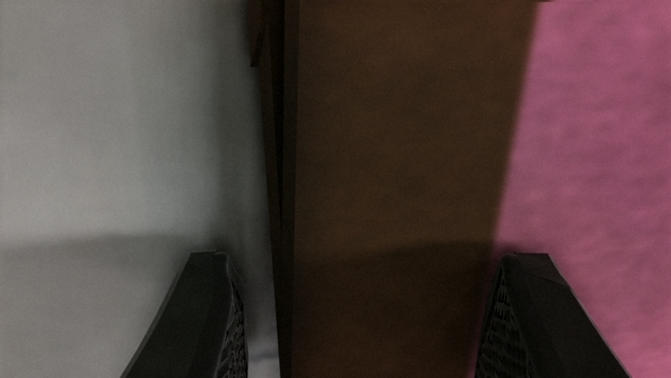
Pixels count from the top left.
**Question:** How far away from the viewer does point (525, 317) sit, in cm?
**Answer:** Around 7.7 centimetres.

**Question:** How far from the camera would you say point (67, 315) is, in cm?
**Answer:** Estimated at 9.8 centimetres.

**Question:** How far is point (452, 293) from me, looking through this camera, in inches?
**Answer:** Roughly 3.7 inches from the viewpoint.

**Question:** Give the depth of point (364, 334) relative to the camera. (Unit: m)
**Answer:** The depth is 0.094 metres.

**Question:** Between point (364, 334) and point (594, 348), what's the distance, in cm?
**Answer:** Roughly 3.0 centimetres.

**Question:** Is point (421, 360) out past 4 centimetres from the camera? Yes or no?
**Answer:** Yes

